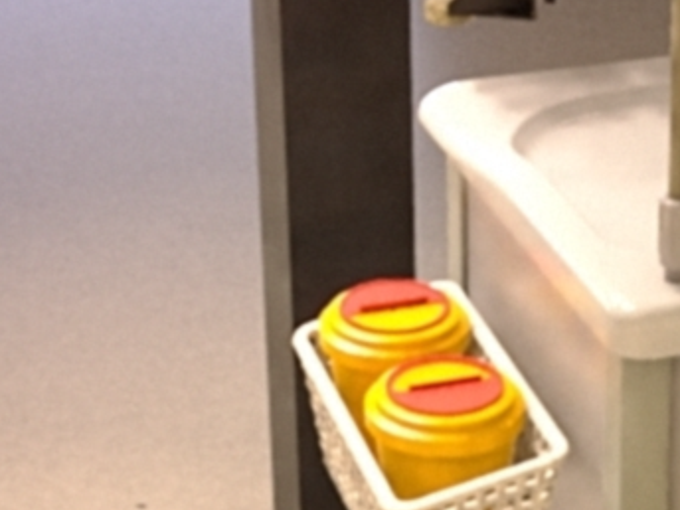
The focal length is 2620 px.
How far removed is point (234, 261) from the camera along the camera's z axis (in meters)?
4.167

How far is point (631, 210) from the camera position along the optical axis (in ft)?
6.800

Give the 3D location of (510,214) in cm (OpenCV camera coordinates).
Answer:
(13.3, -3.2, 203.6)

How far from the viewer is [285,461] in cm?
296.8

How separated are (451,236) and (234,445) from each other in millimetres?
1374

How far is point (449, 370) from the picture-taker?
208.0cm

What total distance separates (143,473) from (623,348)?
180.5cm

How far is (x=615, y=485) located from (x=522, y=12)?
1.696 ft

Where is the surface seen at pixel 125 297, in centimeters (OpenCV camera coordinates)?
(-33.2, 6.6, 406.4)

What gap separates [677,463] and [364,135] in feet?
2.879

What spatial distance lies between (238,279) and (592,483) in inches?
83.05

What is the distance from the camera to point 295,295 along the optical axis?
2.812m

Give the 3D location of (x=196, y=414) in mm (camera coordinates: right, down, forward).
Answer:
(-203, 225, 3722)

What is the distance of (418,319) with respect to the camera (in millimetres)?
2164

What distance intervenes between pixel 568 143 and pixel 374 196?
0.610 metres

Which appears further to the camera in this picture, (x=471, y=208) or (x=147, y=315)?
(x=147, y=315)

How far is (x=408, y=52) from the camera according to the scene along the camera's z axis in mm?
2728

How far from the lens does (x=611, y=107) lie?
226.1 cm

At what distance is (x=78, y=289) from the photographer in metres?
4.094
